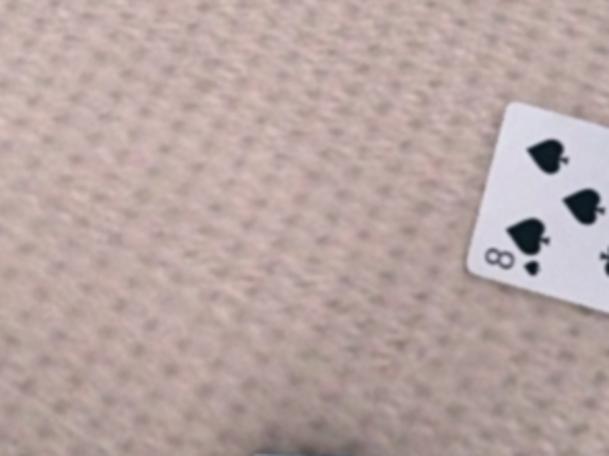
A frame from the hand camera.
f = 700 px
Is the separation between the spot at pixel (449, 288) and the camera under 100 mm? Return a boolean.
False
Find the depth of the spot at pixel (295, 185). Give it in millimetres.
219
How far from the camera would you say the spot at pixel (278, 11) is, in millimetres?
224
Is distance camera to the spot at pixel (85, 87) smaller than 500 mm? Return a boolean.
True
Depth of the spot at pixel (309, 66) from the viewer, in millimetres?
223
what is distance of the spot at pixel (278, 194) to the camera
Give it in millimetres.
219
Depth to the spot at pixel (552, 253), please. Give it in millimetres.
215
